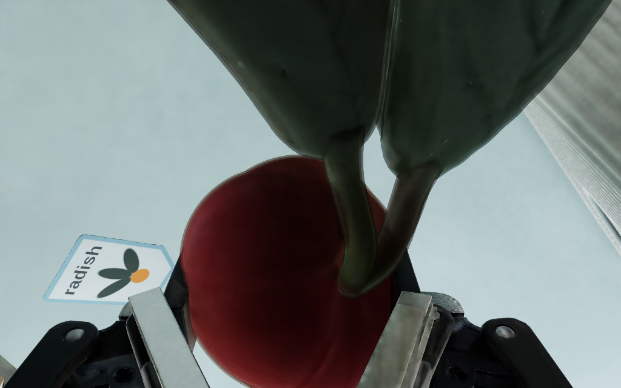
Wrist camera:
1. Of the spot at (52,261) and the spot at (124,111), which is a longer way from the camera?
The spot at (52,261).
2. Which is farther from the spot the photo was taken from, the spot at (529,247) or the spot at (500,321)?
The spot at (529,247).
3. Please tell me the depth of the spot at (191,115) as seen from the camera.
Roughly 28.6 centimetres.
